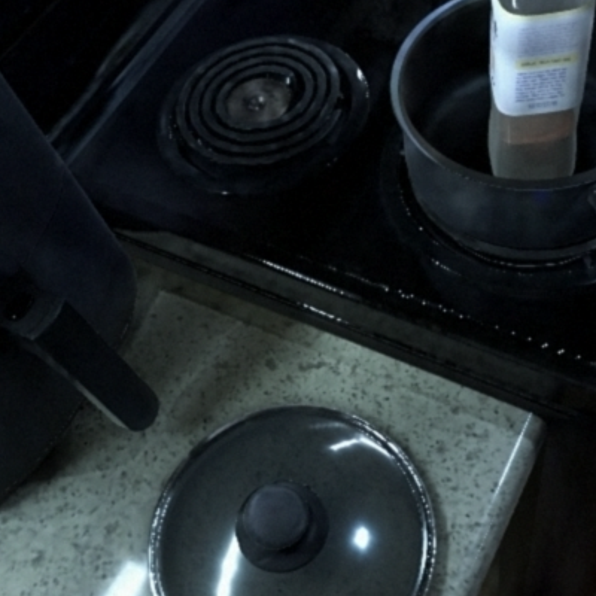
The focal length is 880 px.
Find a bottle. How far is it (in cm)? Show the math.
Position in the image: (550, 26)
Opposite edges: (490, 58), (588, 60)
Size in pixels = √((588 - 490)² + (60 - 58)²) = 98 px
Physical size ≈ 6.1 cm
Distance = focal length · physical size / size in pixels = 880 · 6.1 / 98 = 54.8 cm
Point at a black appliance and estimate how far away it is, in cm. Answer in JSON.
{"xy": [0, 411], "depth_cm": 59.3}
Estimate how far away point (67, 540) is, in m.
0.628
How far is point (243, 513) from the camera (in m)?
0.577
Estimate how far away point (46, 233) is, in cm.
58.4
